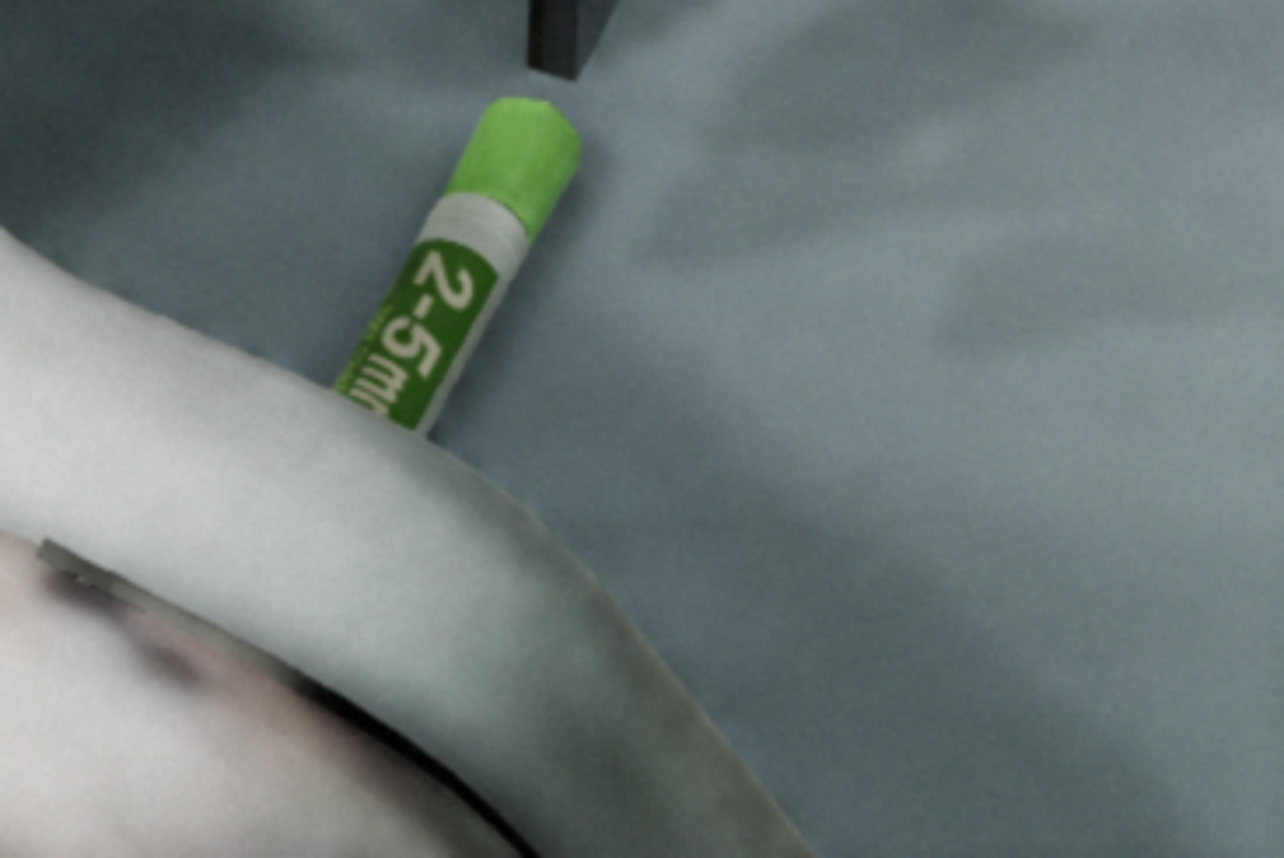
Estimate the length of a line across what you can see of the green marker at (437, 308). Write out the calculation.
True size ~ 1.7 cm
Edge pixels: (392, 283), (482, 333)
Apparent size = sqrt((482 - 392)**2 + (333 - 283)**2) = 103 px
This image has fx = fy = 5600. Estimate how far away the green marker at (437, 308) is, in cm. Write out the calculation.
Depth = focal length * true size / apparent size = 5600 * 1.7 / 103 = 92.4 cm
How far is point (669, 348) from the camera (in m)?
0.90
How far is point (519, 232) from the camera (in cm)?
90.8
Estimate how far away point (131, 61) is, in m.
0.95
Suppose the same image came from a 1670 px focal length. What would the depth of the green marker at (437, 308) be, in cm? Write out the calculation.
Depth = focal length * true size / apparent size = 1670 * 1.7 / 103 = 27.6 cm
